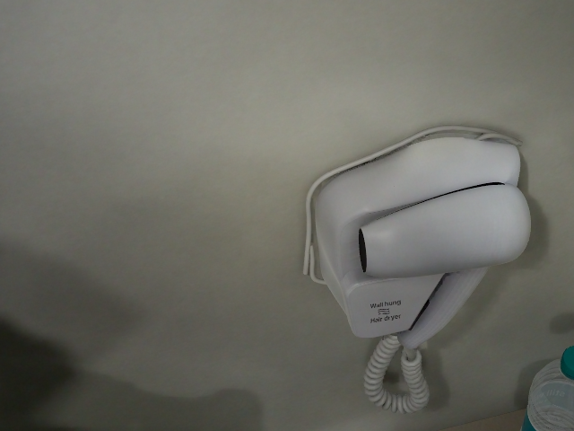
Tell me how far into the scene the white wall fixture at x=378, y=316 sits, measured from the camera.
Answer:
Close to 94 centimeters.
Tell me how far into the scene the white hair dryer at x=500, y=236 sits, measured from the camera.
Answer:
Close to 88 centimeters.
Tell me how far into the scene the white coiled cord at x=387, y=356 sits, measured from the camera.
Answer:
Close to 106 centimeters.
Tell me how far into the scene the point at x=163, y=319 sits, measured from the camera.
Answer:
Close to 101 centimeters.
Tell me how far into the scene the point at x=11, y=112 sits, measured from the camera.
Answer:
Close to 76 centimeters.
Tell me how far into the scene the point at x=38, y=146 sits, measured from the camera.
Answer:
Close to 80 centimeters.
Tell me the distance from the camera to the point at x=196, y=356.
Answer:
Roughly 107 centimeters from the viewpoint.
